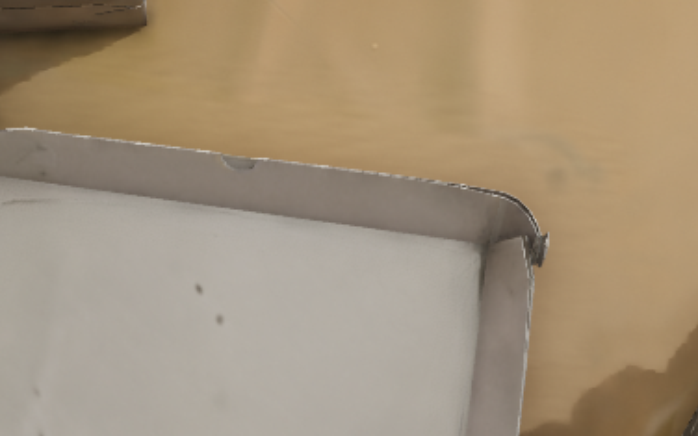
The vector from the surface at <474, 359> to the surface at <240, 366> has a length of 15 cm.
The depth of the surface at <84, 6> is 111 cm.
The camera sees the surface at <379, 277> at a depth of 109 cm.
